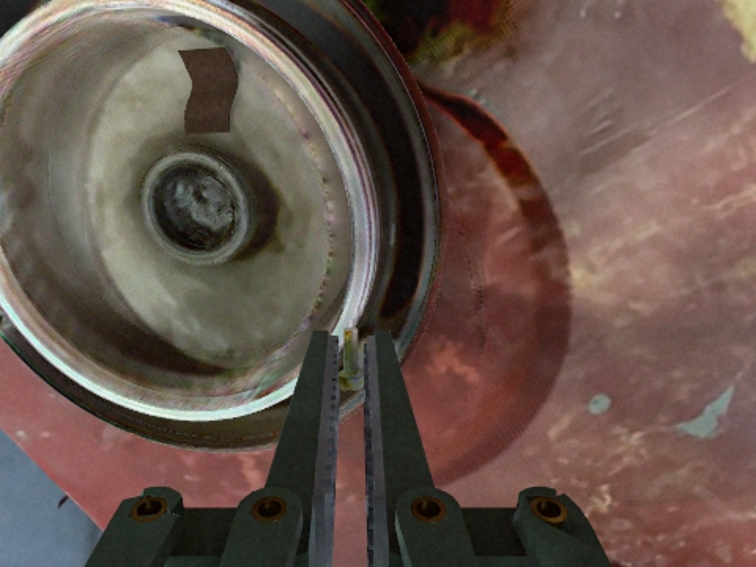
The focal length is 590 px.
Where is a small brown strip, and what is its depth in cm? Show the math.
Position in the image: (211, 63)
Endpoints: (206, 49), (213, 131)
Apparent size = √((213 − 206)² + (131 − 49)²) = 82 px
True size ≈ 2.8 cm
Distance = focal length × true size / apparent size = 590 × 2.8 / 82 = 20.1 cm
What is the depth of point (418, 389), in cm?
24.8
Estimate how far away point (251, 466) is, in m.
0.28
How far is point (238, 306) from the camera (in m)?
0.24
